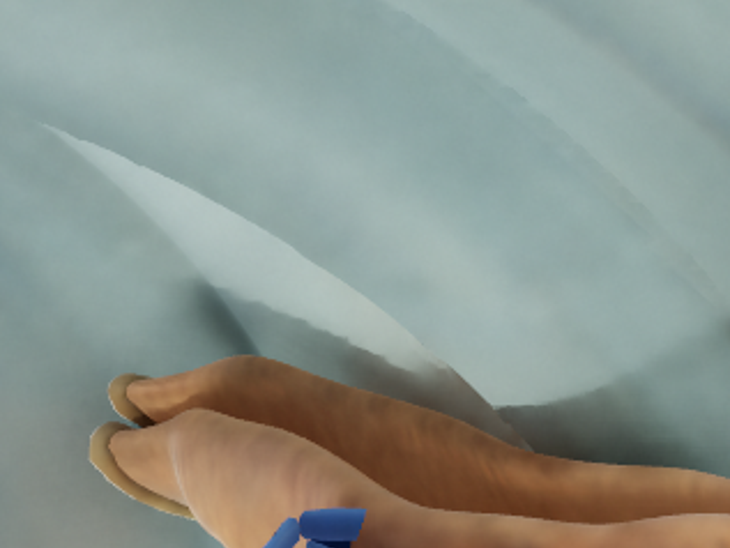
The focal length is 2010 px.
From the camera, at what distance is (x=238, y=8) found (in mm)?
130

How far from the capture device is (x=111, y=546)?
24.0 centimetres

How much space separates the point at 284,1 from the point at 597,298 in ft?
0.11

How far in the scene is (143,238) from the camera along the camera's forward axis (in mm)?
222

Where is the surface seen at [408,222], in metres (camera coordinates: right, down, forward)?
(0.003, -0.004, 0.141)

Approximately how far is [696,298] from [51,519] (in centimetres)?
10.8

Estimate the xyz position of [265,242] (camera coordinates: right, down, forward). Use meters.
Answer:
(-0.008, -0.003, 0.173)

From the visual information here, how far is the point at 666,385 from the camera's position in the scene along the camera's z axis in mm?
153

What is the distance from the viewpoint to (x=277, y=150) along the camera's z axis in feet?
0.44

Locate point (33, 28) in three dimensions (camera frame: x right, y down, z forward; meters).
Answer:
(-0.021, -0.015, 0.125)

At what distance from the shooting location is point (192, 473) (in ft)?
0.62

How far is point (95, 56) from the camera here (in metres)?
0.13

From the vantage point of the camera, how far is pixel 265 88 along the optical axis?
132 mm

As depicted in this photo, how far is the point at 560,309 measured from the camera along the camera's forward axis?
0.15 metres
